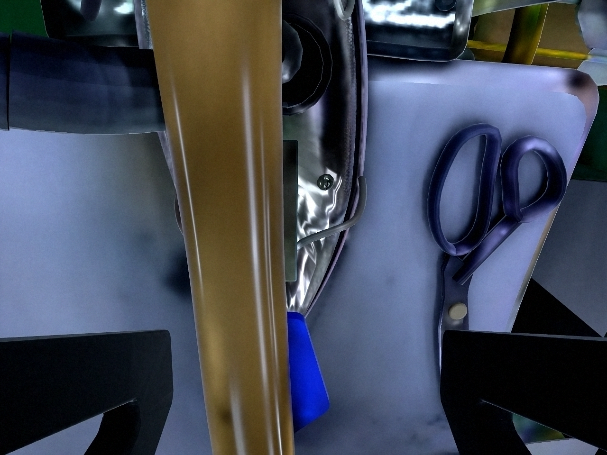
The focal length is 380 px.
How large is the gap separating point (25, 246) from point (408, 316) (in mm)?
247

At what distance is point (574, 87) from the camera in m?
0.21

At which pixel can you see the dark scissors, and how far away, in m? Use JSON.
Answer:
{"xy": [456, 295], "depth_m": 0.249}

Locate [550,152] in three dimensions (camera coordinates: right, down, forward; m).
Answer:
(0.136, -0.041, 0.212)

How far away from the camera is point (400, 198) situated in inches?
9.10

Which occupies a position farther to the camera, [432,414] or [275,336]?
[432,414]

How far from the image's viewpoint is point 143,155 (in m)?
0.21

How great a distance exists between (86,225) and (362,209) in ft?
0.53

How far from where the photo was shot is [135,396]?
5.8cm

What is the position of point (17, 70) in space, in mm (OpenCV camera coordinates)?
(-66, -36, 88)

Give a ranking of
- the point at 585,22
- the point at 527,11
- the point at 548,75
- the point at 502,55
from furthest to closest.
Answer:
the point at 502,55 > the point at 585,22 > the point at 527,11 > the point at 548,75

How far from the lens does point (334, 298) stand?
10.08 inches

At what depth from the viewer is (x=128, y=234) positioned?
0.761ft

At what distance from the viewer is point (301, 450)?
1.013 ft

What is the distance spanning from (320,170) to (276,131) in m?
0.09

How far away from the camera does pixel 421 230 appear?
24.0 centimetres

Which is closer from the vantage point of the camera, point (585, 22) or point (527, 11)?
point (527, 11)

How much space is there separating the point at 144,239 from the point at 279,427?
0.15 metres
